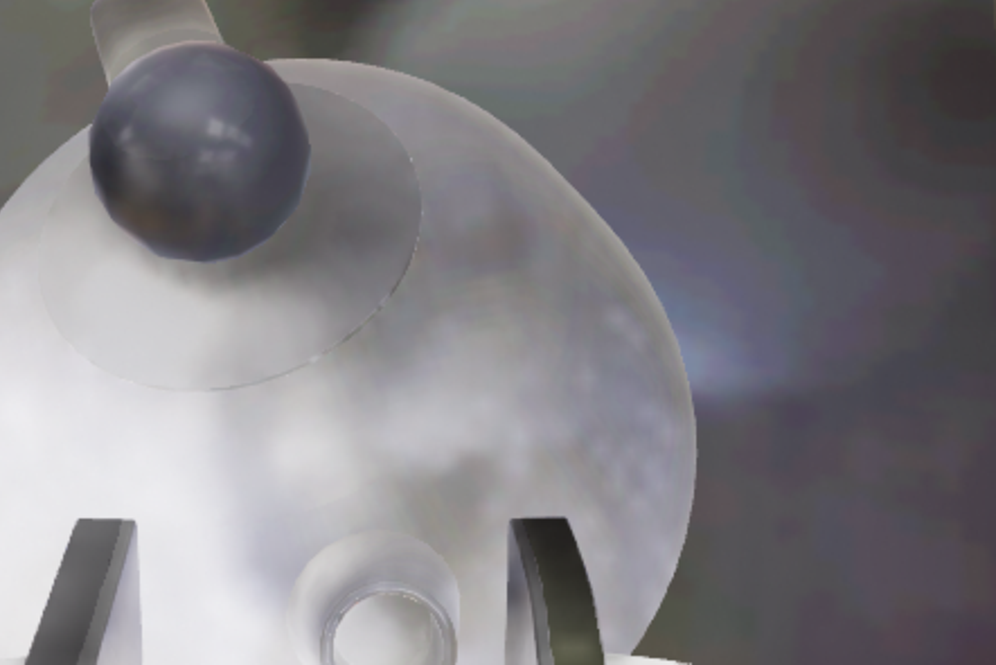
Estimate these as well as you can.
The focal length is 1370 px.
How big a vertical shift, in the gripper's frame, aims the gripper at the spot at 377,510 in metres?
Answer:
0.002 m up.
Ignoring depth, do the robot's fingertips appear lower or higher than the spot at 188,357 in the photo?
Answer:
Lower.
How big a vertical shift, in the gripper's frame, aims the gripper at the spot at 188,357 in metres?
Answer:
0.020 m up.
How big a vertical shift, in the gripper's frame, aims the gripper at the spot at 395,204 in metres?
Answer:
0.037 m up.
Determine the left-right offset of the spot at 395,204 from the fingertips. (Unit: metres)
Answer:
0.011 m right.
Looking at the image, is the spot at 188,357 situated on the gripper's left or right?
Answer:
Left.
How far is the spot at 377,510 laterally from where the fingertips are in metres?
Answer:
0.008 m right.
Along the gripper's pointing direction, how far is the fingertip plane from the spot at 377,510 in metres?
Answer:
0.015 m.
